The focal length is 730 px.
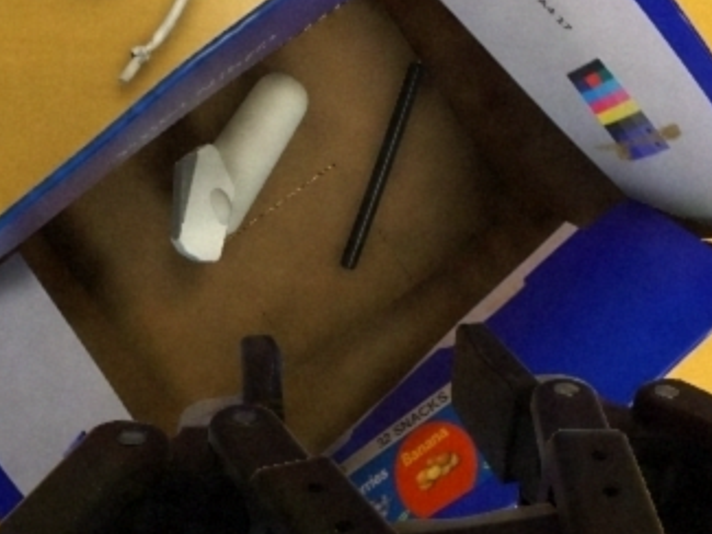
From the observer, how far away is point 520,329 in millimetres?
269

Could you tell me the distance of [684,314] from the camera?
226mm

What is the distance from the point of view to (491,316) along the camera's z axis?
28.2cm

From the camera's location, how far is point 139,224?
39.7 cm

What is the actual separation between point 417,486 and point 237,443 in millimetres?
147

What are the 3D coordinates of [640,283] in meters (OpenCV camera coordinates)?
(0.101, 0.007, 0.247)

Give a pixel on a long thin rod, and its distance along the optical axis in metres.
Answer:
[384, 169], 0.406 metres

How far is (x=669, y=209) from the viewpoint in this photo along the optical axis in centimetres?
25.8

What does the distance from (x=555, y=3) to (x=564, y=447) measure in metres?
0.16

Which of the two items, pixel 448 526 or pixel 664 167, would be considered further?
pixel 664 167

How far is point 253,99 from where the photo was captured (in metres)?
0.37

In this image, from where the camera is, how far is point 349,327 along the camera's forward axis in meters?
0.43

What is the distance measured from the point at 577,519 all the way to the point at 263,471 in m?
0.04

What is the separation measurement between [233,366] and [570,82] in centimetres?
26.6

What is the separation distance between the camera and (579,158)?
31.3cm

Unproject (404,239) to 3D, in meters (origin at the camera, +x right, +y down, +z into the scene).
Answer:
(0.028, -0.016, 0.426)

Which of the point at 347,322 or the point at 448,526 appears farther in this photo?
the point at 347,322

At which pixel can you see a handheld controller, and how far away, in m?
(266, 119), 0.367 m
